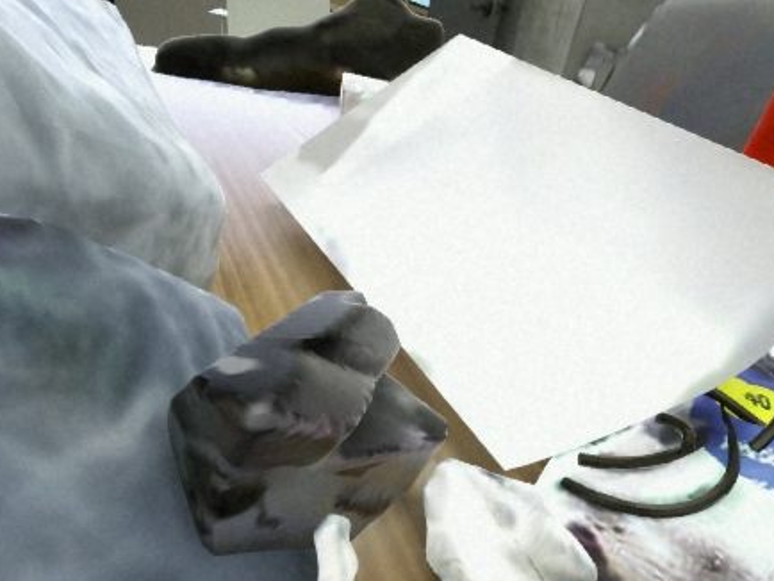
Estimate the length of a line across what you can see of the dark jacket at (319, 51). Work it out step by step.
Actual size ≈ 44.5 cm
Edges: (201, 80), (440, 22)
Apparent size = √((440 - 201)² + (80 - 22)²) = 246 px
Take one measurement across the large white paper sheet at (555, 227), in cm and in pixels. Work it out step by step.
Actual size ≈ 17.7 cm
Edges: (406, 352), (677, 127)
Apparent size = √((677 - 406)² + (352 - 127)²) = 352 px
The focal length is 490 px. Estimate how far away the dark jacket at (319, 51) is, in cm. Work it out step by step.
Distance from the camera = focal length · actual size / apparent size = 490 · 44.5 / 246 = 88.6 cm
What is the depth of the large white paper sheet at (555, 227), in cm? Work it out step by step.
Distance from the camera = focal length · actual size / apparent size = 490 · 17.7 / 352 = 24.6 cm
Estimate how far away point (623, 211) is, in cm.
24.8
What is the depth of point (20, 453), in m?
0.088
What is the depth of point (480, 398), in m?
0.208
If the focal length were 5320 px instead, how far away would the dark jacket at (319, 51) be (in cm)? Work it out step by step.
Distance from the camera = focal length · actual size / apparent size = 5320 · 44.5 / 246 = 962.4 cm
